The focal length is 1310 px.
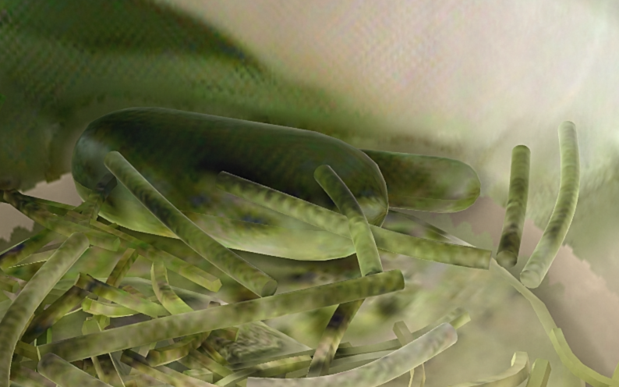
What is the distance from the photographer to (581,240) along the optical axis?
0.437 m

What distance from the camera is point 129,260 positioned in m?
0.378

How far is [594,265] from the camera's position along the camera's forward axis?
431 millimetres

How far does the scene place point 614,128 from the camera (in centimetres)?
43.0

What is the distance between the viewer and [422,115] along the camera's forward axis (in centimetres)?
48.0

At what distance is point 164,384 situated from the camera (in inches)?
13.84

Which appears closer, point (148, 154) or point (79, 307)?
point (79, 307)

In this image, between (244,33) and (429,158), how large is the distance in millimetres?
87

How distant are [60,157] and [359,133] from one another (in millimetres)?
110

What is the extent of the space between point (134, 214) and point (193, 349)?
0.321ft

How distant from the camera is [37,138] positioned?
47.3cm

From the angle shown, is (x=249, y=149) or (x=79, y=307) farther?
(x=249, y=149)

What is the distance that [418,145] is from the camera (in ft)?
1.580

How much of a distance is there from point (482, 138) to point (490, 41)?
3.4 centimetres

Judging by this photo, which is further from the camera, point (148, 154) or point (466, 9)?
point (466, 9)

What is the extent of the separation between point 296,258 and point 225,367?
0.293ft

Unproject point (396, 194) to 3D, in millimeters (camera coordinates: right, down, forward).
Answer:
(30, 0, 458)

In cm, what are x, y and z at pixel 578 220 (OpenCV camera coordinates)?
(9.0, 0.9, 43.9)

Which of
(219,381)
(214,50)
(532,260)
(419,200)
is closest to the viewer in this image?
(219,381)

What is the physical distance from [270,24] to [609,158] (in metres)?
0.137

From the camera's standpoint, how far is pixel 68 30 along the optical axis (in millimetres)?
474

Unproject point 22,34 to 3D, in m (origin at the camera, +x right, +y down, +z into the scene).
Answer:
(-0.101, -0.056, 0.466)

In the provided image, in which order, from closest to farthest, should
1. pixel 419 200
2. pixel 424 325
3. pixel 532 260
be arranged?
pixel 532 260
pixel 424 325
pixel 419 200
